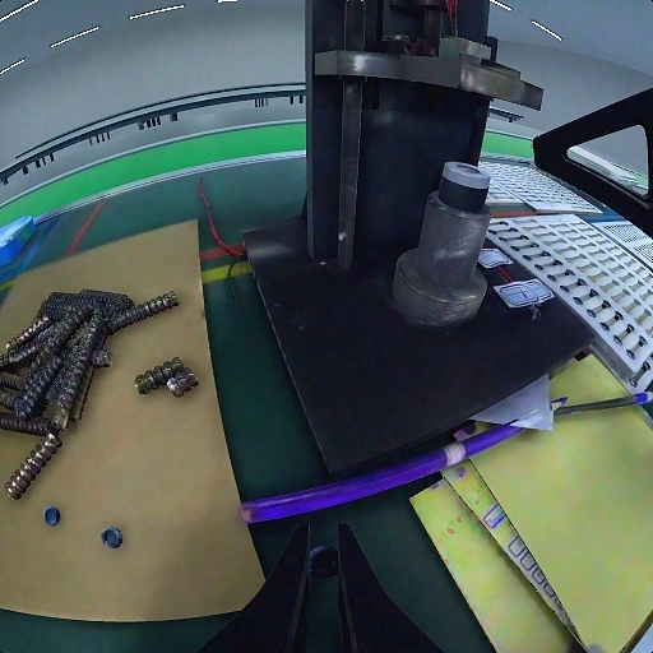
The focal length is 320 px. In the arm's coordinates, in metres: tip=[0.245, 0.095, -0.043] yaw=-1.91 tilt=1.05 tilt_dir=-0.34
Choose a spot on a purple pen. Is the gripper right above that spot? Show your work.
Purple pen: at (304, 498)
Where the gripper would land: (323, 545)
Error right in the picture ~ -0.008 m
Error up in the picture ~ 0.019 m
Picture right, in the arm's axes = (cos(yaw), sin(yaw)) = (cos(-1.91), sin(-1.91)) = (-0.333, -0.943)
Picture up, in the arm's axes = (-sin(yaw), cos(yaw)) = (0.943, -0.333)
Move = error right * picture right + error up * picture up = -0.008 * (-0.333, -0.943) + 0.019 * (0.943, -0.333) = (0.021, 0.001) m
Goal = tip + move = (0.245, 0.095) + (0.021, 0.001) = (0.266, 0.096) m
Distance to move = sqrt(0.021**2 + 0.001**2) = 0.021 m
Lined up (within 0.02 m)? 0.021 >= 0.02, so no
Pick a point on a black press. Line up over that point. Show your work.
Black press: at (332, 290)
Where the gripper would land: (323, 545)
Error right in the picture ~ 0.004 m
Error up in the picture ~ 0.143 m
Picture right, in the arm's axes = (cos(yaw), sin(yaw)) = (cos(-1.91), sin(-1.91)) = (-0.333, -0.943)
Picture up, in the arm's axes = (-sin(yaw), cos(yaw)) = (0.943, -0.333)
Move = error right * picture right + error up * picture up = 0.004 * (-0.333, -0.943) + 0.143 * (0.943, -0.333) = (0.134, -0.051) m
Goal = tip + move = (0.245, 0.095) + (0.134, -0.051) = (0.379, 0.044) m
Distance to move = sqrt(0.134**2 + (-0.051)**2) = 0.143 m
Already lined up (within 0.02 m)? 0.143 >= 0.02, so no
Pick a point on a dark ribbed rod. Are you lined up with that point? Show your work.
Dark ribbed rod: at (31, 401)
Where the gripper would land: (323, 545)
Error right in the picture ~ -0.173 m
Error up in the picture ~ 0.044 m
Picture right, in the arm's axes = (cos(yaw), sin(yaw)) = (cos(-1.91), sin(-1.91)) = (-0.333, -0.943)
Picture up, in the arm's axes = (-sin(yaw), cos(yaw)) = (0.943, -0.333)
Move = error right * picture right + error up * picture up = -0.173 * (-0.333, -0.943) + 0.044 * (0.943, -0.333) = (0.099, 0.148) m
Goal = tip + move = (0.245, 0.095) + (0.099, 0.148) = (0.344, 0.243) m
Distance to move = sqrt(0.099**2 + 0.148**2) = 0.178 m
Lined up (within 0.02 m)? 0.178 >= 0.02, so no
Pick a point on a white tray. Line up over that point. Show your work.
White tray: at (614, 274)
Where the gripper would land: (323, 545)
Error right in the picture ~ 0.304 m
Error up in the picture ~ 0.193 m
Picture right, in the arm's axes = (cos(yaw), sin(yaw)) = (cos(-1.91), sin(-1.91)) = (-0.333, -0.943)
Picture up, in the arm's axes = (-sin(yaw), cos(yaw)) = (0.943, -0.333)
Move = error right * picture right + error up * picture up = 0.304 * (-0.333, -0.943) + 0.193 * (0.943, -0.333) = (0.081, -0.351) m
Goal = tip + move = (0.245, 0.095) + (0.081, -0.351) = (0.326, -0.256) m
Distance to move = sqrt(0.081**2 + (-0.351)**2) = 0.360 m
Already lined up (within 0.02 m)? 0.360 >= 0.02, so no
